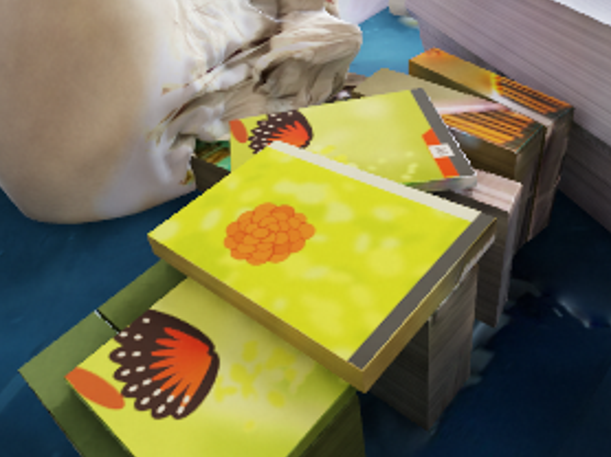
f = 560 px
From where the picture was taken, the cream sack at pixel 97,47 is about 699mm away.
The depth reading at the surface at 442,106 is 653mm.
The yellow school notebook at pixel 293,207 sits 482mm from the camera.
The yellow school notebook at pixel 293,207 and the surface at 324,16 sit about 518mm from each other.
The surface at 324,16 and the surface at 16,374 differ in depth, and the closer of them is the surface at 16,374.
